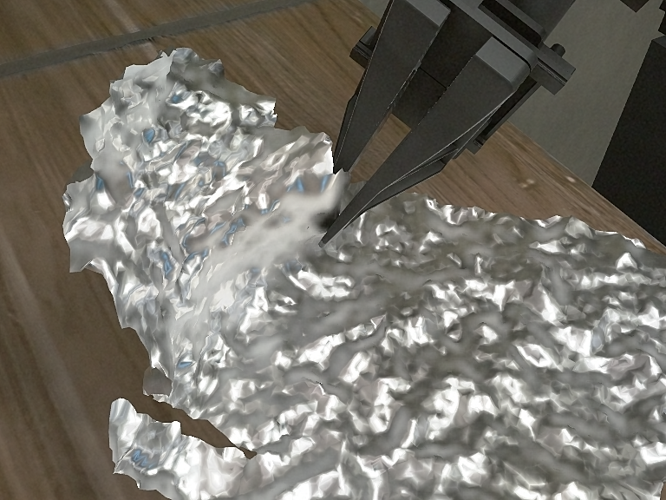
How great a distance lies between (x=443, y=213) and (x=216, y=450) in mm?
194

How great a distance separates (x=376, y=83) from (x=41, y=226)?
0.28 meters

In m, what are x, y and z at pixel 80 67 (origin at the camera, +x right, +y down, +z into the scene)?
(-0.211, -0.152, 0.630)

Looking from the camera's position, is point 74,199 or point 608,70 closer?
point 74,199

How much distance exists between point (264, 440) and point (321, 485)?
1.24 inches

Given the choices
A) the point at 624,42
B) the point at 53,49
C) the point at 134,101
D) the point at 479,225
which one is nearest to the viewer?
the point at 134,101

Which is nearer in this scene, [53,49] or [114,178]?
[114,178]

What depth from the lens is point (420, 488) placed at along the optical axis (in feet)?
1.02

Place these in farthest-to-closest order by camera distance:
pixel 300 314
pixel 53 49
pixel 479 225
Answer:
pixel 53 49 → pixel 479 225 → pixel 300 314

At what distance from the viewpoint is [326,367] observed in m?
0.35

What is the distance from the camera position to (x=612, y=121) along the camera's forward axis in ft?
5.46

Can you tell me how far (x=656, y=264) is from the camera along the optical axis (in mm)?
409

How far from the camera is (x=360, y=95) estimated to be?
1.057 feet

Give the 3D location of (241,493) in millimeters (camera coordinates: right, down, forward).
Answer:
(-38, 101, 313)

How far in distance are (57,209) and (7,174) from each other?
54mm

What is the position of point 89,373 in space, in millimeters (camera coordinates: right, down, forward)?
(-135, 69, 419)

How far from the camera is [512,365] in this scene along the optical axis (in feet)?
1.17

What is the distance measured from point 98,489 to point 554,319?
0.24 meters

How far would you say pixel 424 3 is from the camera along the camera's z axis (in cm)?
28.7

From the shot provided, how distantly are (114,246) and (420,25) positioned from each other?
0.472ft

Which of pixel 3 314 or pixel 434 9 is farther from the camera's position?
pixel 3 314

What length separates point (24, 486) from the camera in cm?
37.0

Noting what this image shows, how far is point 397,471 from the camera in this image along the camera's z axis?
1.039 ft
